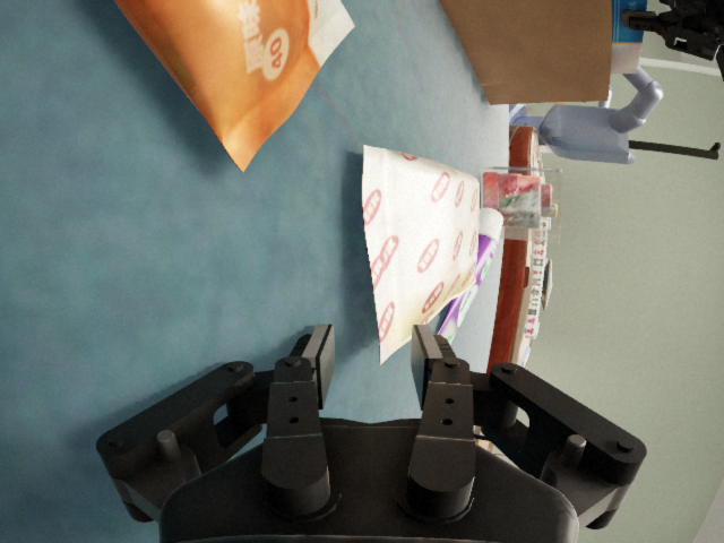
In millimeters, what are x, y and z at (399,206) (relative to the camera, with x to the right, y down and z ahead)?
(19, -33, 179)

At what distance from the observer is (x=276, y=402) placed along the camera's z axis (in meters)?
0.08

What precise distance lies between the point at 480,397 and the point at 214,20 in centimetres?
13.1

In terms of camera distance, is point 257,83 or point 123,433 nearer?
point 123,433

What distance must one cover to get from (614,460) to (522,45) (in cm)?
37.1

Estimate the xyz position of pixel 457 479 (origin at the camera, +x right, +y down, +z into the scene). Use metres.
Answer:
(0.016, 0.035, 0.052)

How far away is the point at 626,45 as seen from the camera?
26.4cm

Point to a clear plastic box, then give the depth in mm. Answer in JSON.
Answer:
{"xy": [534, 199], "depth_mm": 368}

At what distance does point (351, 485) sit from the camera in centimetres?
6.1

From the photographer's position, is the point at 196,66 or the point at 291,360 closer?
the point at 196,66

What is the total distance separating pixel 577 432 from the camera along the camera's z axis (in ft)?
0.23

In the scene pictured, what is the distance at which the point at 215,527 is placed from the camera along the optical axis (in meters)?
0.05

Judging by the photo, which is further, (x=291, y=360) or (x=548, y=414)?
(x=291, y=360)

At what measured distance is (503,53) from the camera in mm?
304

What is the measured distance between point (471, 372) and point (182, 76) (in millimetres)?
126

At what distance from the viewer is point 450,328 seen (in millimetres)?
314

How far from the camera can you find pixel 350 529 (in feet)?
0.16

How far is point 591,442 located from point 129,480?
109 mm
